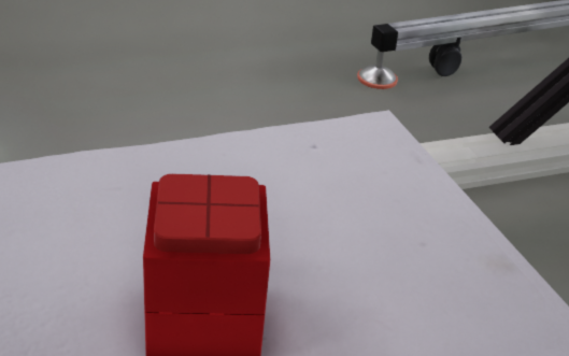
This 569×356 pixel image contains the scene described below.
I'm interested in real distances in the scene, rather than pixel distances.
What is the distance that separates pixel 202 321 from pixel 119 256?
0.053 m

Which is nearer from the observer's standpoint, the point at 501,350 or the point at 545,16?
the point at 501,350

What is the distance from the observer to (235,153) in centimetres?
30.3

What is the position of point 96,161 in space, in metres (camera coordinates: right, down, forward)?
(-0.068, -0.006, 0.291)

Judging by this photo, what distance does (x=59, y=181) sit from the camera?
28.0 cm

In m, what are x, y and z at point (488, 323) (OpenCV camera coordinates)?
(0.061, 0.043, 0.243)

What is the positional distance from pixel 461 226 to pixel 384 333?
0.199 feet

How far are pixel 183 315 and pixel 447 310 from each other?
0.084 metres

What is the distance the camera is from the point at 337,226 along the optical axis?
0.897 ft

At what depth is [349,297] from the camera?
24.7 centimetres

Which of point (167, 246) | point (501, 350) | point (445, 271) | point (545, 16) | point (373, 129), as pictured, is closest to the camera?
point (167, 246)

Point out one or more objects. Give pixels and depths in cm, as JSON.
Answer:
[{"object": "red toy brick", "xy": [193, 268], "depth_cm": 20.0}]

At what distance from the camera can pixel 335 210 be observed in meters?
0.280

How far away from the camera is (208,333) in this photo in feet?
0.702

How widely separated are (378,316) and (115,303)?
77 millimetres

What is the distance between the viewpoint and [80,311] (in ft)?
0.763

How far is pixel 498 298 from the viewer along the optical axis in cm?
25.2
